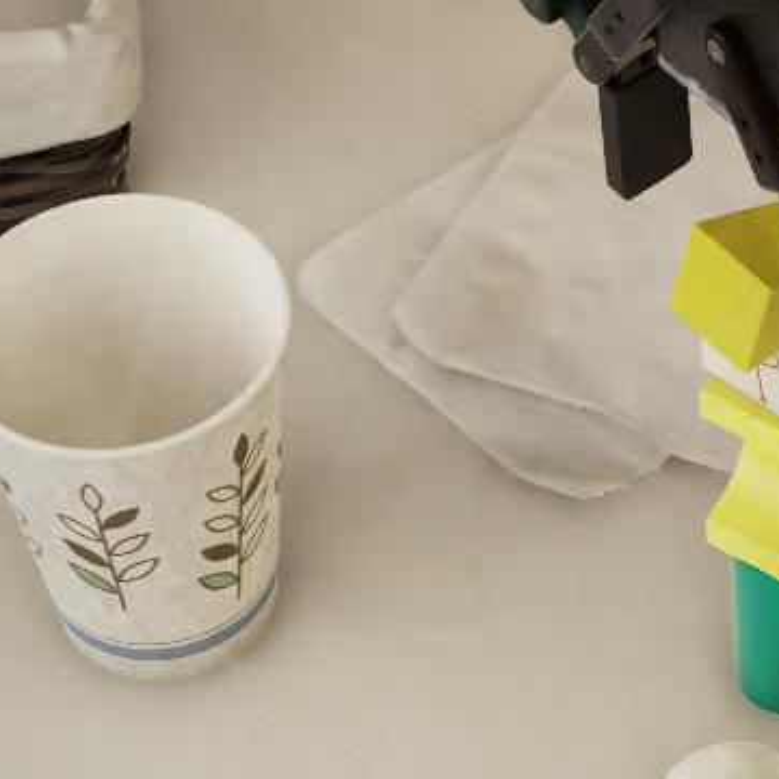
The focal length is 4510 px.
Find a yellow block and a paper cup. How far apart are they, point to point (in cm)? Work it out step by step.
Yellow block: at (767, 509), depth ≈ 114.6 cm
Paper cup: at (96, 403), depth ≈ 121.3 cm
Offset across the image ≈ 18.1 cm
Depth offset = 121.3 - 114.6 = 6.7 cm
Straight-line distance = sqrt(offset across the image^2 + depth offset^2) = sqrt(18.1^2 + 6.7^2) = 19.3 cm
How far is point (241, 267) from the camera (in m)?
1.169
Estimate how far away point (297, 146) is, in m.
1.336
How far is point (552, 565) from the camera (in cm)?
123.0
